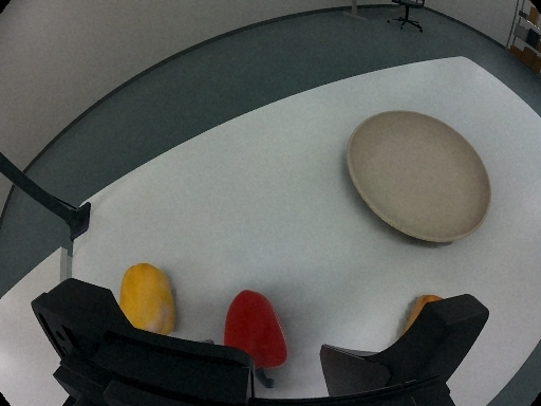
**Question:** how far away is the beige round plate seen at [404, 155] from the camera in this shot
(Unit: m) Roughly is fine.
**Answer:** 0.29 m

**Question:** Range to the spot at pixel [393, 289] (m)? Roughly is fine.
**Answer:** 0.21 m

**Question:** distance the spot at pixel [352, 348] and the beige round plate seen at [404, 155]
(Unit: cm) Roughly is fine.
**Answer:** 26 cm

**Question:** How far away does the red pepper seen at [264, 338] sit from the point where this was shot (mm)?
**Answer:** 170 mm

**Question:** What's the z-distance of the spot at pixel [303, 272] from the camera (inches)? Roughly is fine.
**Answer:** 10 in

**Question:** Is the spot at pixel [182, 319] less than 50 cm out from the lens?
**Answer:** yes

